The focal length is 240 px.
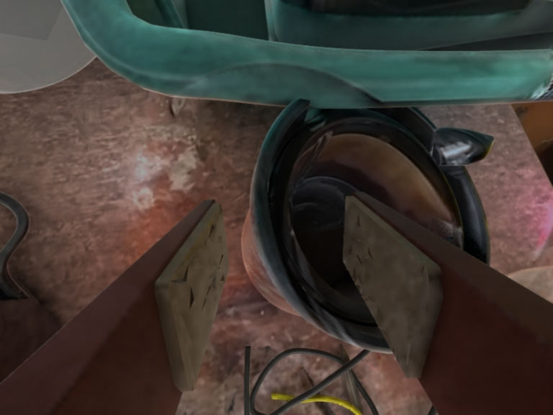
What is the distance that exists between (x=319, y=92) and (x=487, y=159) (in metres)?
0.192

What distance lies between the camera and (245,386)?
136mm

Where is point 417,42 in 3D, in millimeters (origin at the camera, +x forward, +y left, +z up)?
(146, -88, 102)

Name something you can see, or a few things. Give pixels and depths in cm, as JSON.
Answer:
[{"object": "yellow wire", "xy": [334, 400], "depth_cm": 13.6}]

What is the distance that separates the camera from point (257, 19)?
210 mm

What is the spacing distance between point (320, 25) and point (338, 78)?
62mm

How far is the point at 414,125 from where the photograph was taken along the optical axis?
0.111 metres

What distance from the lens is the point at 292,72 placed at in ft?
0.253

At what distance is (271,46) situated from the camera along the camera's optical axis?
76 millimetres

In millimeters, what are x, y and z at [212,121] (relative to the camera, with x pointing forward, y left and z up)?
(184, 50, 67)

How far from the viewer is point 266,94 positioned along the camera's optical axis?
80 millimetres

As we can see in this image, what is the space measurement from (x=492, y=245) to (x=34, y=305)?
0.306m

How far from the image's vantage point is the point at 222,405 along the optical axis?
0.456 ft

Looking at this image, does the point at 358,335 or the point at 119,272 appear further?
the point at 119,272

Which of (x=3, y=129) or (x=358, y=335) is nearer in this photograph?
(x=358, y=335)

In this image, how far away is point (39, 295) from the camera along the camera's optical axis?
14.7 cm

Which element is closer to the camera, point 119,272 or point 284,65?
point 284,65

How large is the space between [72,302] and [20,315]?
0.022 meters
